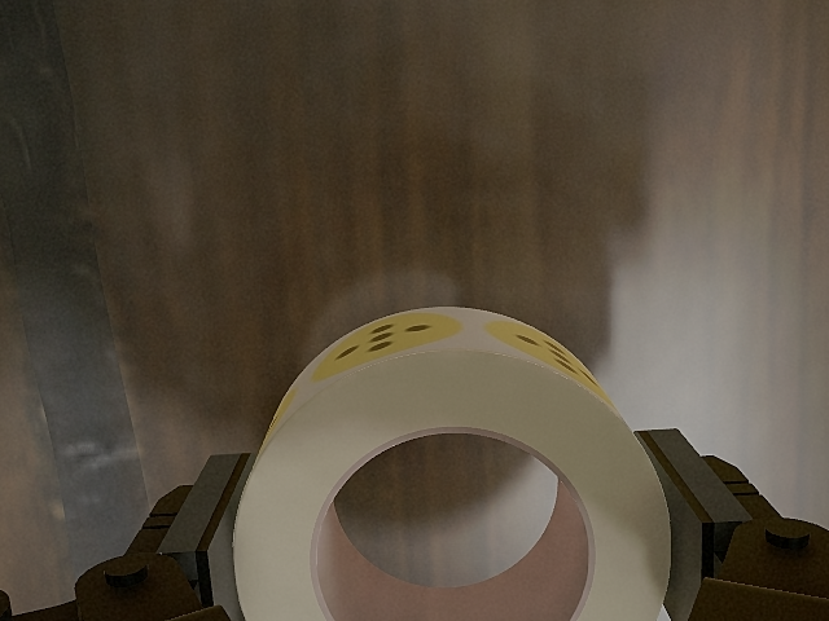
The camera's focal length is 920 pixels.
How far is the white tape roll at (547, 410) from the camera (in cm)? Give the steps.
Physical size ~ 5.6 cm
Edge pixels: (253, 463), (651, 463)
Size in pixels = 651 - 253 = 398 px
Distance = focal length * physical size / size in pixels = 920 * 5.6 / 398 = 12.9 cm
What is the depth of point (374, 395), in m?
0.126
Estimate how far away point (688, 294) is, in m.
0.176
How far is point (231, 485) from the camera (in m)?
0.136
